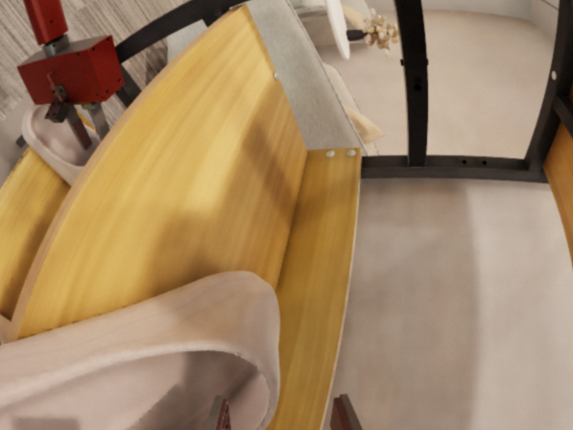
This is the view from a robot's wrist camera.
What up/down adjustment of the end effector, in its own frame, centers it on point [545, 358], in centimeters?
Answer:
Move the gripper 6 centimeters down.
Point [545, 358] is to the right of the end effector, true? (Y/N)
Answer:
Y.
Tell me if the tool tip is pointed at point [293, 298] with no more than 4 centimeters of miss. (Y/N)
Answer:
Y.
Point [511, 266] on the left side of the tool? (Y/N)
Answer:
N.
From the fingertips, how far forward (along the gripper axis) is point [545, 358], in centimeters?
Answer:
Roughly 7 centimeters.
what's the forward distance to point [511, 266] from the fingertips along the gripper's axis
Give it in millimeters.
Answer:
150 millimeters along the approach axis.
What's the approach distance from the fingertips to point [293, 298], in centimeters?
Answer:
Around 18 centimeters to go.
